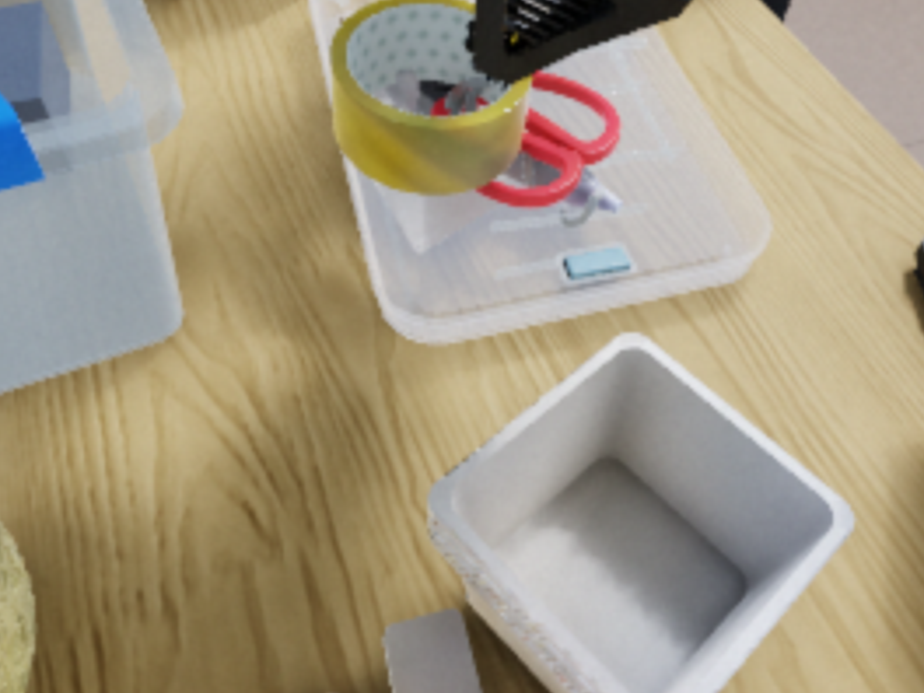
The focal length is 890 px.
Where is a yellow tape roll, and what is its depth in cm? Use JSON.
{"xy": [421, 19], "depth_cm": 41.8}
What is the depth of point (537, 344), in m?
0.413
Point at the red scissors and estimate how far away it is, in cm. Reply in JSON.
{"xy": [558, 145], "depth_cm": 43.8}
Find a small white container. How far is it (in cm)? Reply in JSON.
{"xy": [656, 582], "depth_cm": 32.1}
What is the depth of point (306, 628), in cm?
32.5
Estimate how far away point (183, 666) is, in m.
0.313
